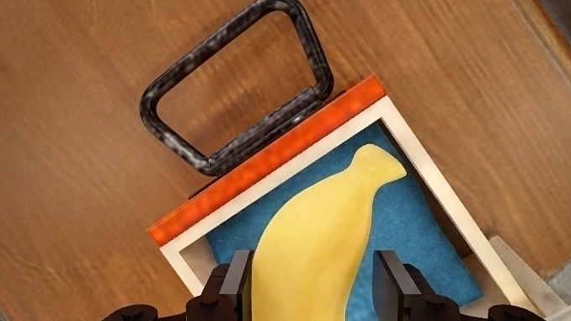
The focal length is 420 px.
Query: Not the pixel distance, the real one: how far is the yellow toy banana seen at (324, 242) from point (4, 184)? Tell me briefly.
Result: I'd say 253 millimetres.
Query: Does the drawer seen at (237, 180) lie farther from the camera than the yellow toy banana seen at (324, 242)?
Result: yes
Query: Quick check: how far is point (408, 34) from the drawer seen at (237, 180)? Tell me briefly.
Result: About 132 millimetres, straight-line.
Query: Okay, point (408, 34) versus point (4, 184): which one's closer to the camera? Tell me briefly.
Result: Point (408, 34) is closest.
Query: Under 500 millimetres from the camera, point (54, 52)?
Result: yes
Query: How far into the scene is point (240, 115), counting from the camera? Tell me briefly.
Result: 253 millimetres from the camera.
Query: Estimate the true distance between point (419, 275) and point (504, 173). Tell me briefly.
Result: ~127 millimetres
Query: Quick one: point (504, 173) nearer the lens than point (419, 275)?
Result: no
